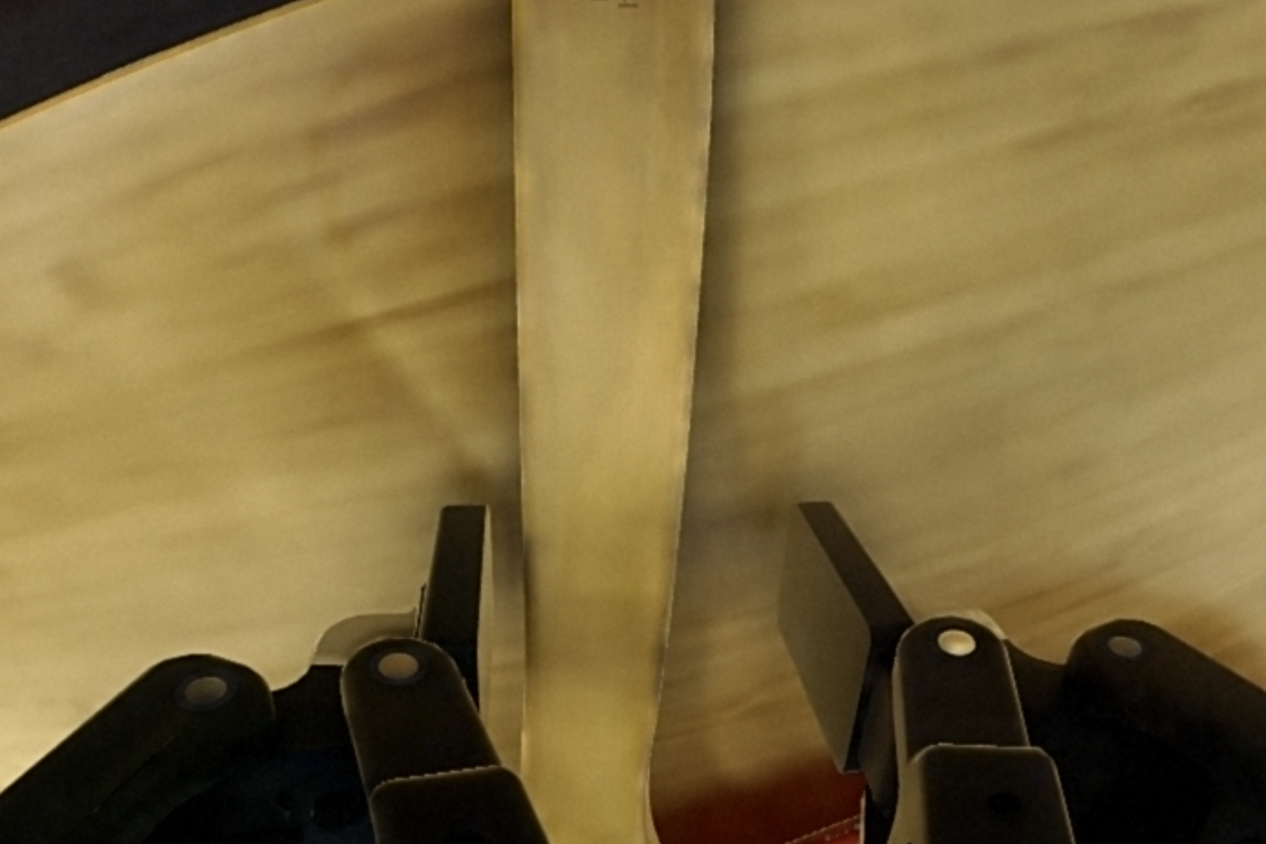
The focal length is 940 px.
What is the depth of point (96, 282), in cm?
12.3
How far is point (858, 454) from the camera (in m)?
0.14
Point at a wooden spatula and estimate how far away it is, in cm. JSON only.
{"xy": [599, 650], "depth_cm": 11.9}
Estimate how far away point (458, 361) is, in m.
0.13
